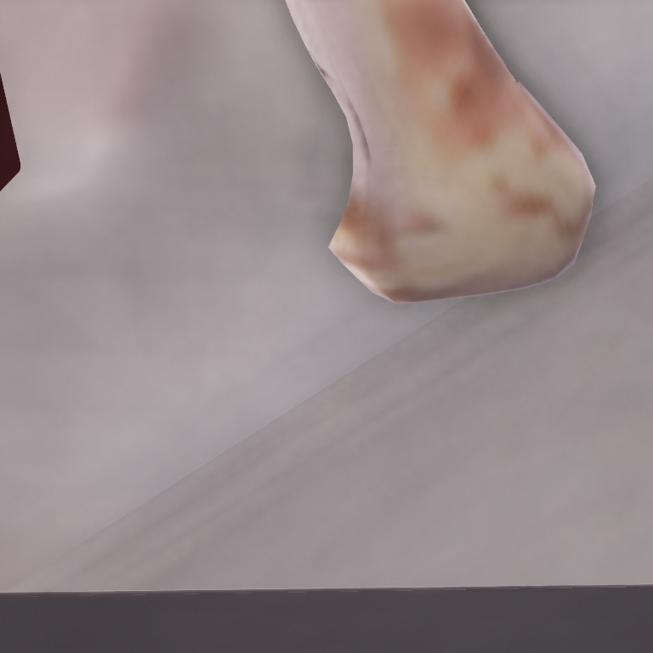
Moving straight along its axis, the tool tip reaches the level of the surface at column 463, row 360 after 3.8 centimeters.
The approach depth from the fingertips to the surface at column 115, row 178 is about 3.2 centimeters.
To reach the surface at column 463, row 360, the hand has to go right.
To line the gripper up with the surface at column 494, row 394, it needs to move 2.6 centimeters to the right.
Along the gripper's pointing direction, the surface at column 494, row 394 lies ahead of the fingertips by 2.5 centimeters.
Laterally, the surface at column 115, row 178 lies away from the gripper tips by 4.7 centimeters to the left.
